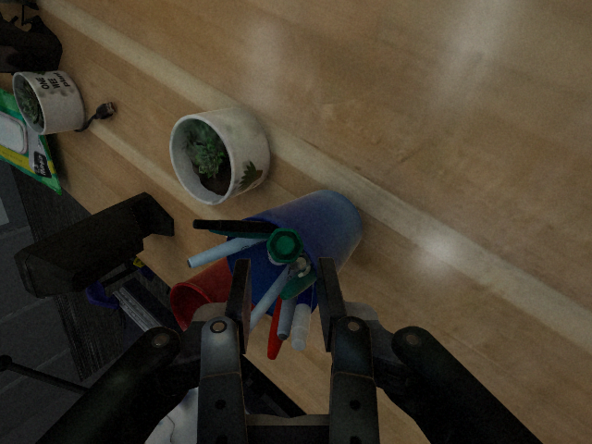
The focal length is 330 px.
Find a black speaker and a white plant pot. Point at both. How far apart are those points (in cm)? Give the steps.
Black speaker: pixel (64, 268), depth: about 33.6 cm
White plant pot: pixel (219, 167), depth: about 30.2 cm
Gap across the image: about 19.3 cm
Depth gap = 33.6 - 30.2 = 3.4 cm
Straight-line distance = sqrt(gap across the image^2 + depth gap^2) = sqrt(19.3^2 + 3.4^2) = 19.6 cm
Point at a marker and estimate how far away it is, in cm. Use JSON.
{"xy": [304, 303], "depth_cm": 21.2}
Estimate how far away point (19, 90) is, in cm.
43.1
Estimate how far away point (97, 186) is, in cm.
53.6
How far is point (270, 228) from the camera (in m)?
0.21
